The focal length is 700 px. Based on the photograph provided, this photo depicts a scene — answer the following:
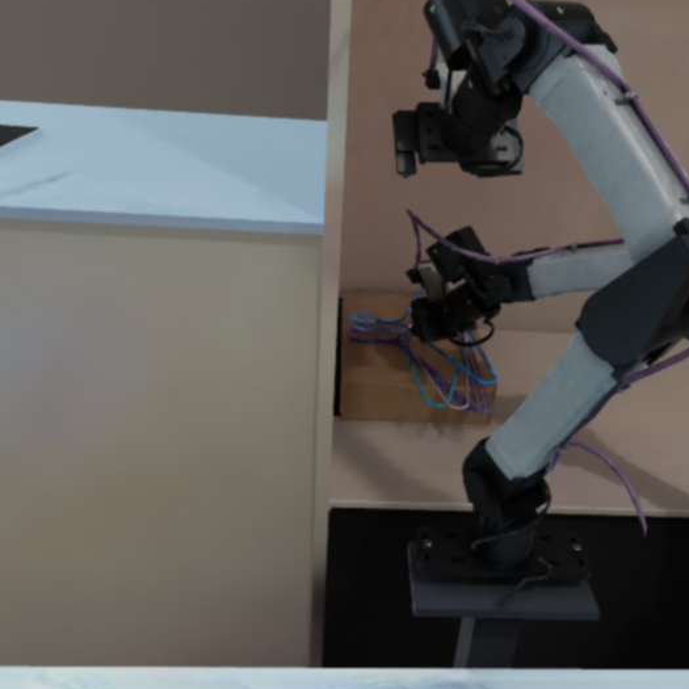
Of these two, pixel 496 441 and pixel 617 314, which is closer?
pixel 617 314

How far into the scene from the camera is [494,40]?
58.0cm

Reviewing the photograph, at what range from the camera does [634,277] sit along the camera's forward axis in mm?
536

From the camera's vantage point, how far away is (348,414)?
1.152 meters

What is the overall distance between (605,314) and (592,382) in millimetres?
76

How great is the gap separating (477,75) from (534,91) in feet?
0.228

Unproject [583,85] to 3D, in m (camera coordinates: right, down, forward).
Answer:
(0.191, -0.206, 0.552)

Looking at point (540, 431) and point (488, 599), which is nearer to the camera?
point (540, 431)

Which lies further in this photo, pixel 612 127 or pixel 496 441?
pixel 496 441

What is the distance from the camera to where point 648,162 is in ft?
1.747

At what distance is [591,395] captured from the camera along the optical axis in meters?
0.622

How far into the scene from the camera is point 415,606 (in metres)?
0.773

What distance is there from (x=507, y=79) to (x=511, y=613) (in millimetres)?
559

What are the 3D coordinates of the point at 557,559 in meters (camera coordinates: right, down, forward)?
(0.247, 0.250, 0.801)

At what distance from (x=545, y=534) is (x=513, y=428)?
8.02 inches

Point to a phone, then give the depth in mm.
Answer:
(0, 137), 1012 mm

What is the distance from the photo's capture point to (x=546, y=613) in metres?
0.774

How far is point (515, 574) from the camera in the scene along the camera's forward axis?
2.572 ft
